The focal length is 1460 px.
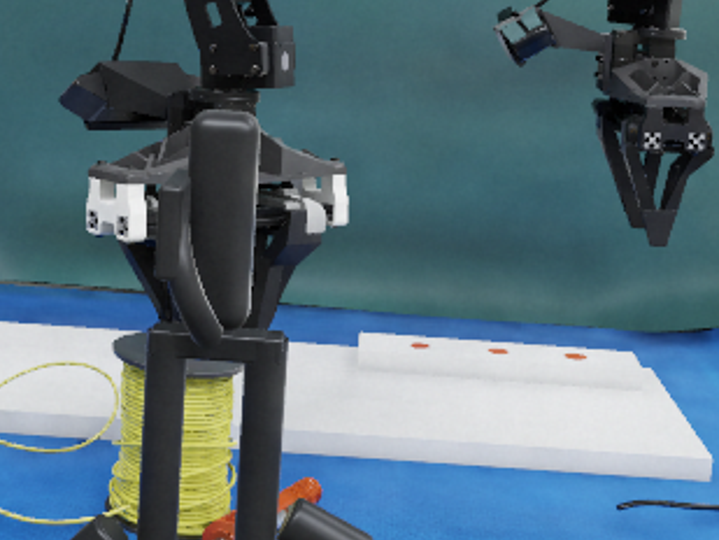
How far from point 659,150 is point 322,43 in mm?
445

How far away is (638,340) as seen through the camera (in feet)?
4.389

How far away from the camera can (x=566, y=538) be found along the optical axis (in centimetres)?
85.8

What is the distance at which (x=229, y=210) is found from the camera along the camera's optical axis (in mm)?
613

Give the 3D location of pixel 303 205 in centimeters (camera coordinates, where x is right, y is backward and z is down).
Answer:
(-3.2, -83.2, -3.7)

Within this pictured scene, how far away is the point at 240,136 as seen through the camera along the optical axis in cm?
60.6

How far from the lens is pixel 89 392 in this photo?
1016 mm

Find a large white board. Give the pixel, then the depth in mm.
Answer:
(452, 415), 1021 mm

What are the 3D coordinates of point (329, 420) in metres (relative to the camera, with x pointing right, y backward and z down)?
(-0.020, -0.991, 0.101)

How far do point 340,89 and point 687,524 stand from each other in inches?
23.40

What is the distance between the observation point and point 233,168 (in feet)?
1.999

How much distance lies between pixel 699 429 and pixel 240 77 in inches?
19.03

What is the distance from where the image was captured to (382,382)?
1087 mm

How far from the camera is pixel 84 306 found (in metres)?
1.319

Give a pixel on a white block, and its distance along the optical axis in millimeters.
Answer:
(554, 366), 1112 millimeters
